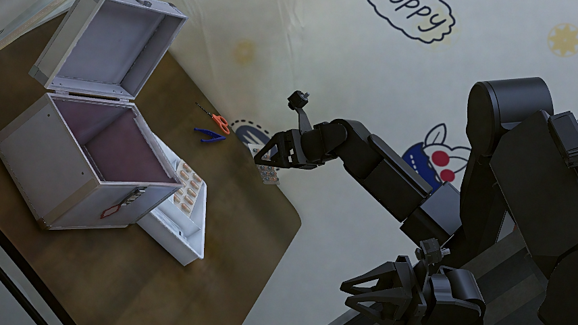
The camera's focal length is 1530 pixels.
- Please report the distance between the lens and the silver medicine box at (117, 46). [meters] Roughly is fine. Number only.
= 2.3
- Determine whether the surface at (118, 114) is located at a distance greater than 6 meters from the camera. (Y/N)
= N
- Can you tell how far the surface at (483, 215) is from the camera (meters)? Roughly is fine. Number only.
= 2.6
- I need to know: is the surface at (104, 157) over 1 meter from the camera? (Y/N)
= Y
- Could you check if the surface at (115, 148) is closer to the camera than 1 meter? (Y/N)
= N
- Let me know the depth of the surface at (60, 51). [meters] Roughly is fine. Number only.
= 2.2
